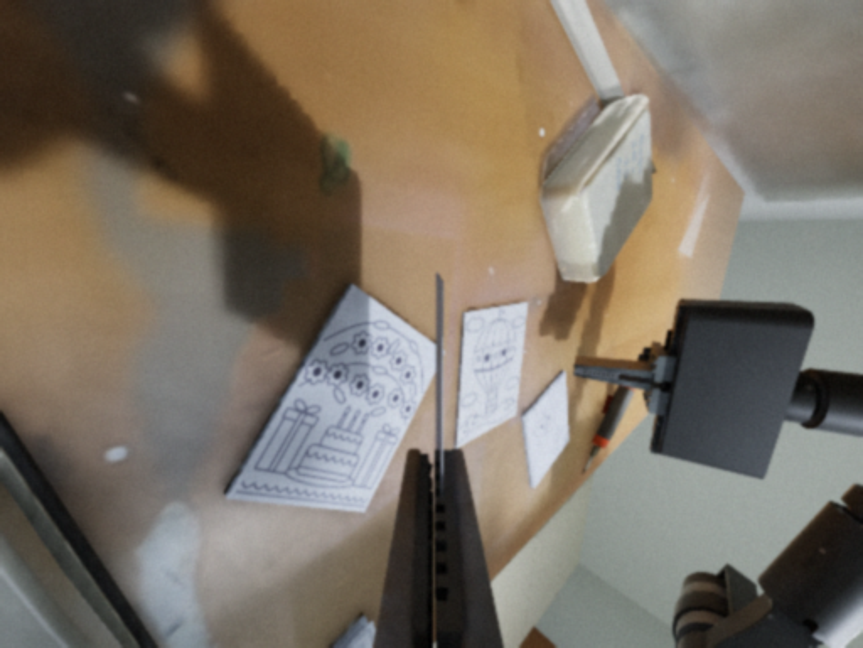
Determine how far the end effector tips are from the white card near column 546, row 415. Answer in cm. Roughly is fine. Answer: Roughly 34 centimetres
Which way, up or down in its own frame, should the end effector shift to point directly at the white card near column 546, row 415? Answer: Down
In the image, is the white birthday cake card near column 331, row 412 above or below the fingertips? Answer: Above
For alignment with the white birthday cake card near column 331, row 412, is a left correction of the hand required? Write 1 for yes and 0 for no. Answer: 1
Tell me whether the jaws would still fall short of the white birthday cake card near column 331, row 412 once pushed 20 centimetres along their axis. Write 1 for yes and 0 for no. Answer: 0
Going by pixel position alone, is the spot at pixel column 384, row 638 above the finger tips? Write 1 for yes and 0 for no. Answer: 0
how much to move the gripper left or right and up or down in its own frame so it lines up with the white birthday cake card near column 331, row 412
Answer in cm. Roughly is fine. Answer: Left 6 centimetres / down 4 centimetres
